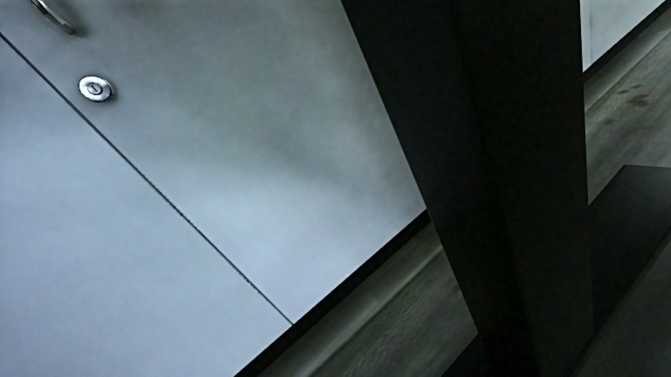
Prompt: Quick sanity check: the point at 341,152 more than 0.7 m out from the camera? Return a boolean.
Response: false

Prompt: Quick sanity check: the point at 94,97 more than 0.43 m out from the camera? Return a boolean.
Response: false

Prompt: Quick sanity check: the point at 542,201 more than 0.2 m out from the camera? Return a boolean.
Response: false

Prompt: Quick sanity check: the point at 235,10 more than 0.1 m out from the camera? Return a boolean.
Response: true

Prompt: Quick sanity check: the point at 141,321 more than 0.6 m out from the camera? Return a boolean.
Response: false

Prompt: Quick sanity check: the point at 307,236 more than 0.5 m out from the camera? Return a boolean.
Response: false

